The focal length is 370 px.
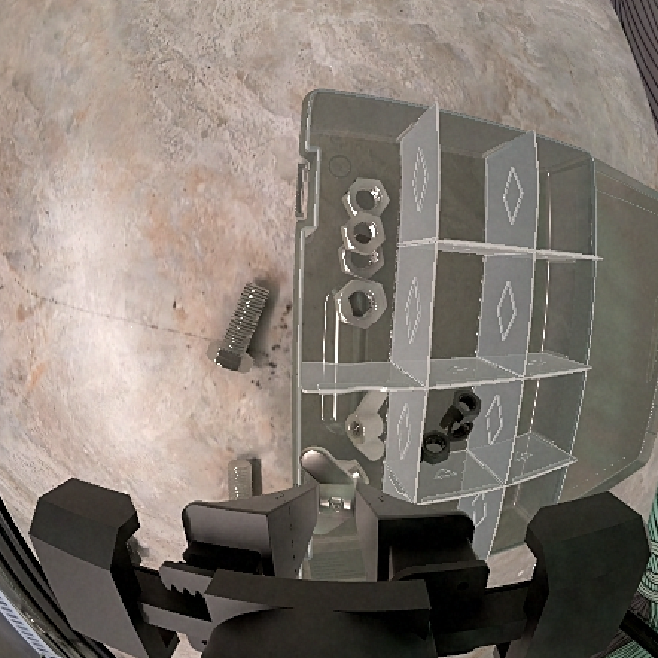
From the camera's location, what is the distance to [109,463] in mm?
221

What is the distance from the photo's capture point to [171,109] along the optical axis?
19.0 centimetres

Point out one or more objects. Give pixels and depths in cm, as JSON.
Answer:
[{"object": "silver nut", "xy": [375, 186], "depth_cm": 20.2}, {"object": "silver fastener", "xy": [334, 496], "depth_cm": 15.6}]

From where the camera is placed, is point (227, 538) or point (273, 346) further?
point (273, 346)

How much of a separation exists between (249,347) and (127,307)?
0.08m

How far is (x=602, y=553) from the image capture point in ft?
0.21

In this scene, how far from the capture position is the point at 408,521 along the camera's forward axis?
96 mm

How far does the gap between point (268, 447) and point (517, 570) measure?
30.6 cm

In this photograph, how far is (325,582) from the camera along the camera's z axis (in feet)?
0.24

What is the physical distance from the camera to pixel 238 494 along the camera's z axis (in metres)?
0.22

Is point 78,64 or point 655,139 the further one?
point 655,139

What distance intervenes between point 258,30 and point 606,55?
350 mm

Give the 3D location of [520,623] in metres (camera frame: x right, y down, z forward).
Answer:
(0.049, 0.084, 0.070)

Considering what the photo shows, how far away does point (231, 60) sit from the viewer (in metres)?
0.19

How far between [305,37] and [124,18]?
0.453 feet

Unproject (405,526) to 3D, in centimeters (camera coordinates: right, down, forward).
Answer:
(2.1, 5.8, 9.6)

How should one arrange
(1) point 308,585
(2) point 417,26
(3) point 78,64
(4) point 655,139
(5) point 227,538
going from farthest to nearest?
1. (4) point 655,139
2. (2) point 417,26
3. (3) point 78,64
4. (5) point 227,538
5. (1) point 308,585

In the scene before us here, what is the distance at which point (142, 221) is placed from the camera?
200 mm
